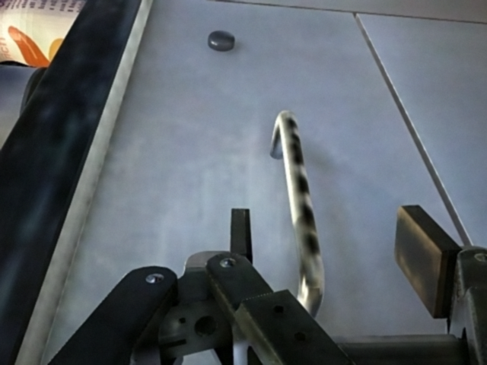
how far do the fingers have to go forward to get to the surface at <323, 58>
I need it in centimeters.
17.9

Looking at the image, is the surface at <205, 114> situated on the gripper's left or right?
left

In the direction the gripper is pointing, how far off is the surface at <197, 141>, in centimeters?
8.0

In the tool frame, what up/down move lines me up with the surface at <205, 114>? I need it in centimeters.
up: 2.3

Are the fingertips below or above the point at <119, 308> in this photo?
above

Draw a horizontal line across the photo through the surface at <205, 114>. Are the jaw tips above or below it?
below

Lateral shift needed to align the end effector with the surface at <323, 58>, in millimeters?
right: 31

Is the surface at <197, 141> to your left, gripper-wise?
yes

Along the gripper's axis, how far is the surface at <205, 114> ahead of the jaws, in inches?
4.1

